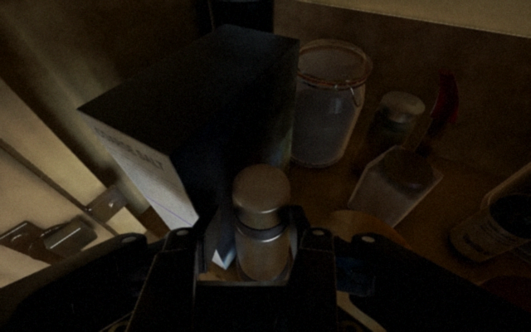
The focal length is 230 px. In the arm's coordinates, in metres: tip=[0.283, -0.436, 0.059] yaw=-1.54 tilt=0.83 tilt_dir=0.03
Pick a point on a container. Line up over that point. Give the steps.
Container: pixel (503, 234)
Where the gripper would land: (258, 257)
Gap right in the picture ~ 0.202 m
Gap up in the picture ~ 0.011 m
Picture right, in the arm's axes = (cos(yaw), sin(yaw)) = (cos(-1.54), sin(-1.54)) = (0.031, -1.000)
Picture up, in the arm's axes = (-sin(yaw), cos(yaw)) = (1.000, 0.031)
Move = gap right * picture right + gap up * picture up = 0.202 * (0.031, -1.000) + 0.011 * (1.000, 0.031) = (0.017, -0.202) m
Goal = tip + move = (0.283, -0.436) + (0.017, -0.202) = (0.300, -0.638) m
Length of the move = sqrt(0.017**2 + (-0.202)**2) = 0.203 m
Lined up before the move (within 0.02 m)? 0.203 >= 0.02, so no
